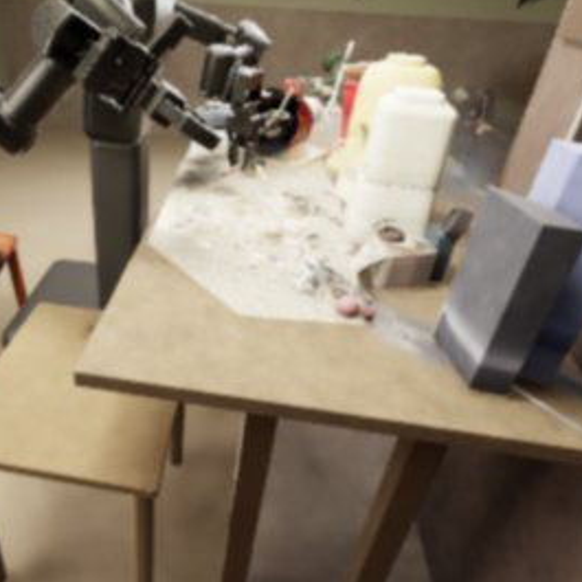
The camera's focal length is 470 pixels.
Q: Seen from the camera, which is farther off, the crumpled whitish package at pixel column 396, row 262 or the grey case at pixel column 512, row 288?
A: the crumpled whitish package
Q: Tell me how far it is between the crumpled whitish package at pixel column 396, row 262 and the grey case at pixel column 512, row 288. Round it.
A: approx. 10 inches
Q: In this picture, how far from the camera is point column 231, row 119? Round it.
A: approx. 47 inches
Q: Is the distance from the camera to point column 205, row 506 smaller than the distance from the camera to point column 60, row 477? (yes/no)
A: no
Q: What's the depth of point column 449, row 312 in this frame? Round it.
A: approx. 31 inches
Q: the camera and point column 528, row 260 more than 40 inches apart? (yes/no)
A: no
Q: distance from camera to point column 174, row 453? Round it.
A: approx. 53 inches
